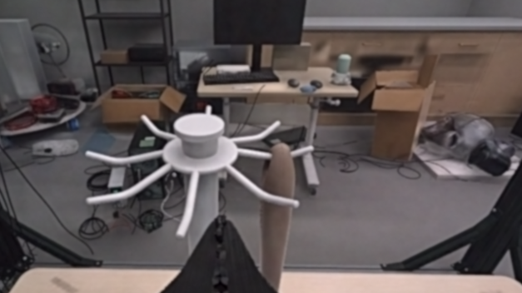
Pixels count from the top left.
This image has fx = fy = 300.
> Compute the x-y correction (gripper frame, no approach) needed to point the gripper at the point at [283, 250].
right: 37 mm; down: 70 mm
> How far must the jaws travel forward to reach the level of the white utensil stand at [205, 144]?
55 mm
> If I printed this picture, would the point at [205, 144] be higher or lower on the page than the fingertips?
higher
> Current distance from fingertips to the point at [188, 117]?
73 mm
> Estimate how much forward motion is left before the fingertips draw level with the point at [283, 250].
58 mm
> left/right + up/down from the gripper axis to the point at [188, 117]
left: 18 mm; up: 12 mm
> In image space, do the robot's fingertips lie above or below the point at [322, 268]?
above
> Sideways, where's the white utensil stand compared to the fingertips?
left: 9 mm
